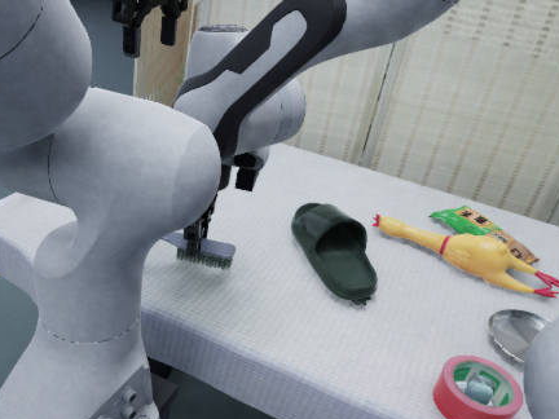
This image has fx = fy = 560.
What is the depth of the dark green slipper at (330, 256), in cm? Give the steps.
True size ≈ 12.1 cm
Opposite edges: (311, 268), (367, 234)
Apparent size = √((367 − 311)² + (268 − 234)²) = 66 px
Depth = focal length × true size ÷ apparent size = 560 × 12.1 ÷ 66 = 102.7 cm
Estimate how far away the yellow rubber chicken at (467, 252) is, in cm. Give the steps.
True size ≈ 6.6 cm
Opposite edges: (460, 268), (475, 235)
Apparent size = √((475 − 460)² + (268 − 235)²) = 36 px
Depth = focal length × true size ÷ apparent size = 560 × 6.6 ÷ 36 = 102.7 cm
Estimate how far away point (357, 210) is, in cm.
116.8
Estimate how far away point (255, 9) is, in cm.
131.7
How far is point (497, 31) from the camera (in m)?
1.21
